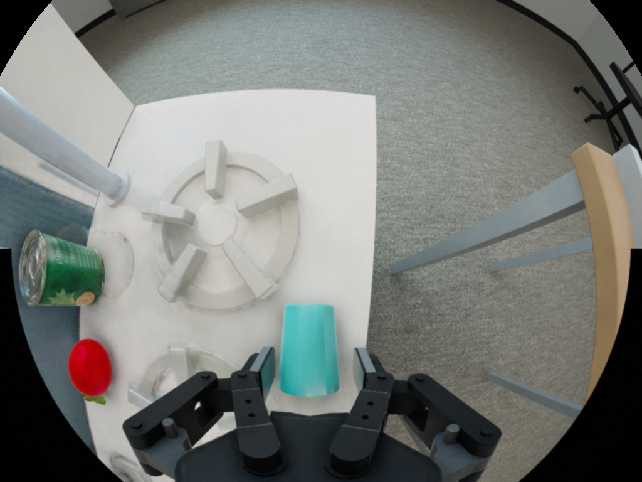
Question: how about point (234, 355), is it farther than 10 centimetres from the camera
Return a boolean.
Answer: True

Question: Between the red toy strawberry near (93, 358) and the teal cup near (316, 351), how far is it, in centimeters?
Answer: 19.7 centimetres.

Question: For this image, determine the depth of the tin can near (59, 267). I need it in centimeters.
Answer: 12.1 centimetres.

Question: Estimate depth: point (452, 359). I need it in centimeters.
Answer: 62.1 centimetres.

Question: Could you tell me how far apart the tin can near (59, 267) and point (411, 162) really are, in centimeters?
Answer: 85.3 centimetres.

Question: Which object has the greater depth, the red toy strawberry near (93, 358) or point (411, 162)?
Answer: Point (411, 162).

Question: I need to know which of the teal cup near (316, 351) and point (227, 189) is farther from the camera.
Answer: Point (227, 189).

